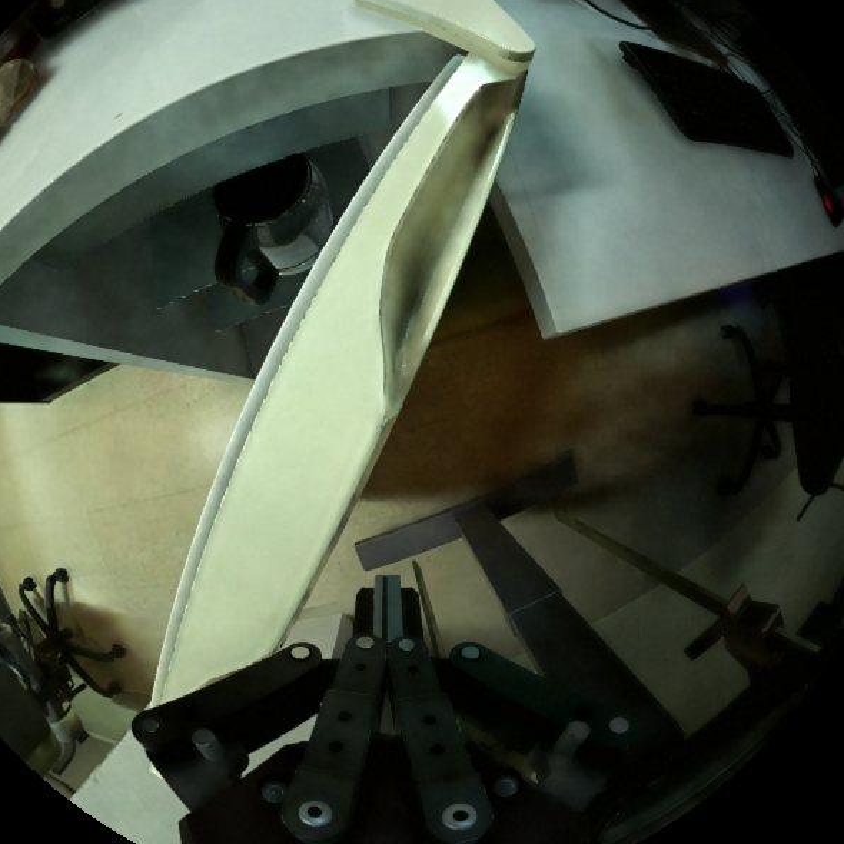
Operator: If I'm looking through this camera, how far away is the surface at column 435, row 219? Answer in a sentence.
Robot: I'd estimate 0.141 m.
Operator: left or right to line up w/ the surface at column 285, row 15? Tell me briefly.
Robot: left
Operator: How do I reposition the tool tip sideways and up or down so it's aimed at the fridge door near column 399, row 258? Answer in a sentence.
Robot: Jog 0.005 m right and 0.131 m up.
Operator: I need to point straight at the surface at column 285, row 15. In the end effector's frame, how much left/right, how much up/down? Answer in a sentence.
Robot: It's 0.056 m left and 0.291 m up.
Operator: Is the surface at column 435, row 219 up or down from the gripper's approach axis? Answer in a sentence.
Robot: It's up in the gripper's frame.
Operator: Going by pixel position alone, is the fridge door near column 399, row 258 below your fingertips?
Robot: No.
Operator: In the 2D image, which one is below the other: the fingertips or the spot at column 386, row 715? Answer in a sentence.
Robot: The spot at column 386, row 715 appears below the fingertips in the 2D image.
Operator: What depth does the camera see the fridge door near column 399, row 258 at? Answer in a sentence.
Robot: It's roughly 0.127 m from the lens.
